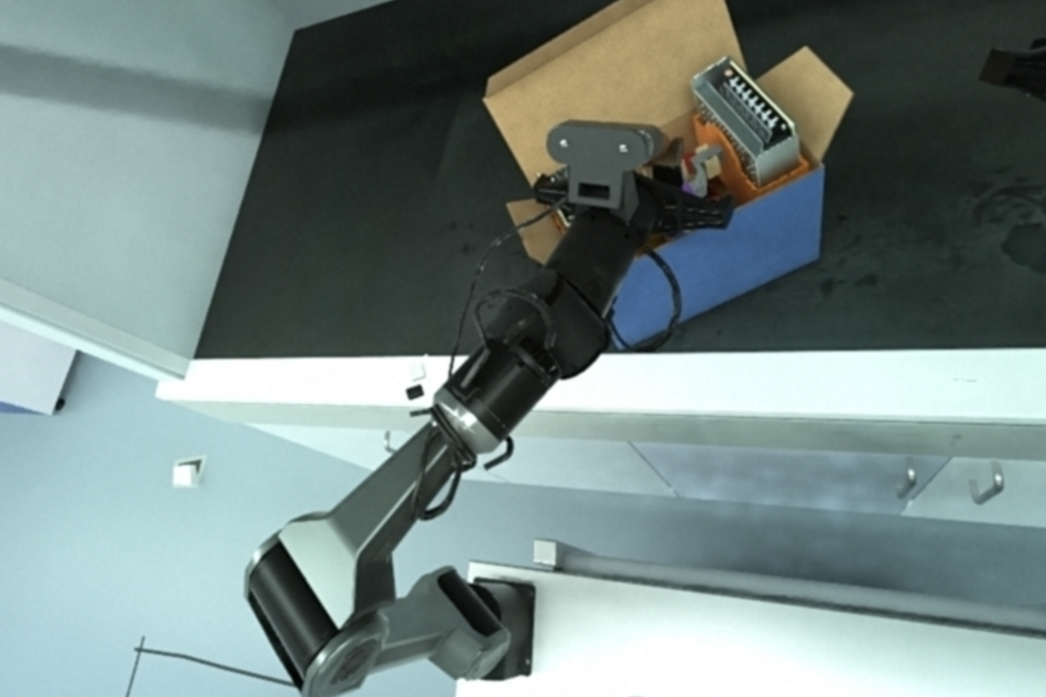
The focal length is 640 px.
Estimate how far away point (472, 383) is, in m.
0.422
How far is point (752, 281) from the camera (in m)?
0.705
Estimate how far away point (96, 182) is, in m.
0.947
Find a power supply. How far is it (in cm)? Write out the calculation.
Position in the image: (760, 126)
Endpoints: (704, 70), (790, 172)
Apparent size = sqrt((790 - 704)^2 + (172 - 70)^2) = 133 px
Physical size: about 12.0 cm
Distance from the camera = focal length * physical size / apparent size = 640 * 12.0 / 133 = 57.7 cm
